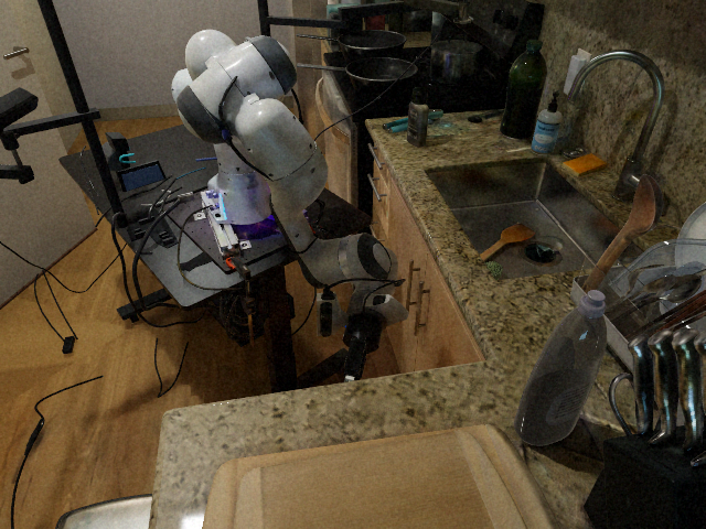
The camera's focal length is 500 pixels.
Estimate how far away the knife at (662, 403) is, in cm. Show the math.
Actual size ≈ 12.8 cm
Edges: (662, 329), (662, 444)
Size in the image = 444 - 329 = 115 px
Distance from the camera = focal length · actual size / size in the image = 500 · 12.8 / 115 = 55.7 cm
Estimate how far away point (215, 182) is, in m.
1.319
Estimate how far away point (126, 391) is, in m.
1.872
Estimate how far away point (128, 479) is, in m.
1.601
